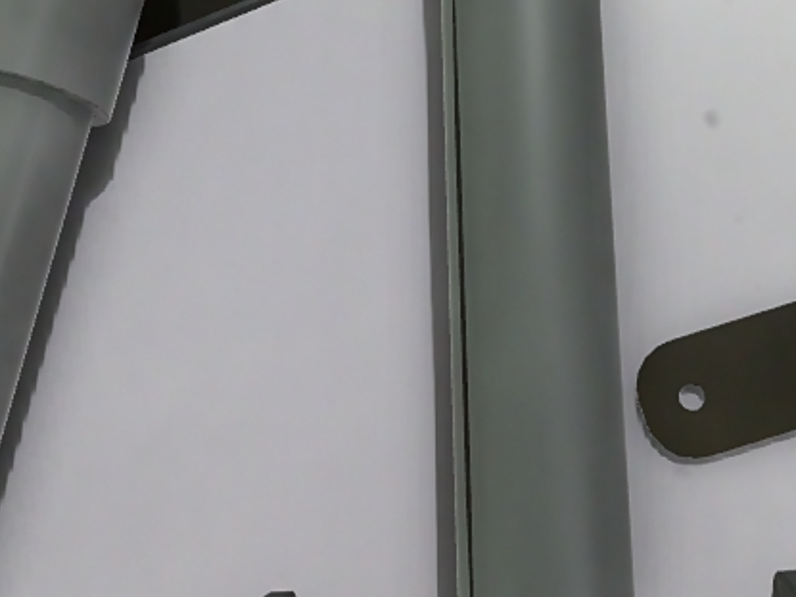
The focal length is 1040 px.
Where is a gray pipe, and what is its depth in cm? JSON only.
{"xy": [545, 590], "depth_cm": 15.0}
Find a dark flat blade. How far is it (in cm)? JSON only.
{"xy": [756, 381], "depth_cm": 18.0}
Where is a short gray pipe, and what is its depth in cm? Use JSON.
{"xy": [66, 18], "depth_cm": 17.5}
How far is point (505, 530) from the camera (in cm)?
15.4
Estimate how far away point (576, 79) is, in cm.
16.7
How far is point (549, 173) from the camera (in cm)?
16.2
